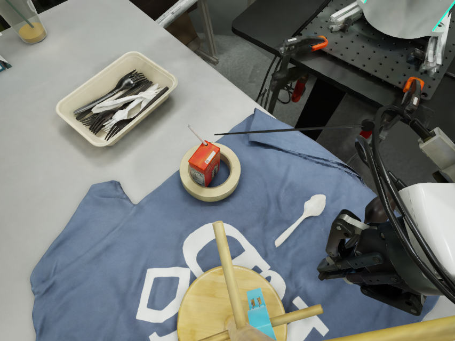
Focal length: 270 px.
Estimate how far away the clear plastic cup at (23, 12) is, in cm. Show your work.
True span ≈ 7.5 cm
Endpoints: (9, 25), (33, 4)
Apparent span = √((33 − 9)² + (25 − 4)²) = 32 px
Depth = focal length × true span / apparent span = 270 × 7.5 / 32 = 63.3 cm
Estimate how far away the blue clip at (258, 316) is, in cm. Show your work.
True span ≈ 2.2 cm
Endpoints: (248, 320), (268, 314)
Apparent span = √((268 − 248)² + (320 − 314)²) = 21 px
Depth = focal length × true span / apparent span = 270 × 2.2 / 21 = 28.3 cm
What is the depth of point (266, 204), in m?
0.497
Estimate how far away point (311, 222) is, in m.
0.481
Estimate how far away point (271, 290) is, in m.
0.422
